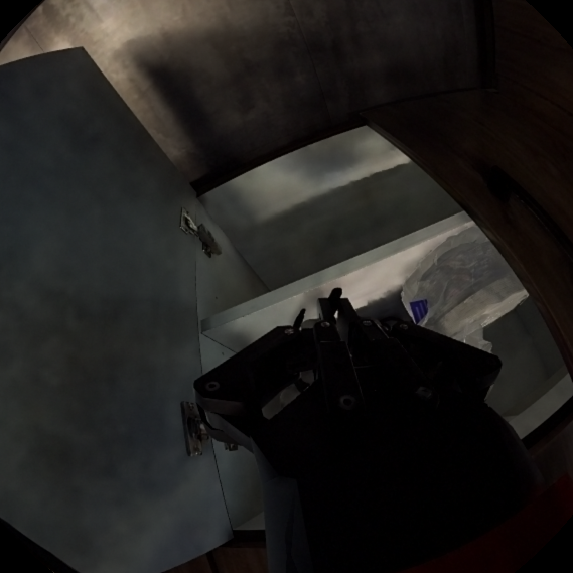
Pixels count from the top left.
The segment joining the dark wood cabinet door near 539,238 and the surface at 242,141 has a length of 576 millimetres.
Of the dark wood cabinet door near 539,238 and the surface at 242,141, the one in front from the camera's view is the dark wood cabinet door near 539,238.
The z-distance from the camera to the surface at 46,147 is 134 millimetres.
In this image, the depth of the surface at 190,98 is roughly 395 millimetres.
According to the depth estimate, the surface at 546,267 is 169 millimetres from the camera.
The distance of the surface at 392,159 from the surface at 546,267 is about 426 millimetres.
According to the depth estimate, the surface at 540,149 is 231 millimetres from the camera.
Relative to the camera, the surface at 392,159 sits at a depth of 498 millimetres.
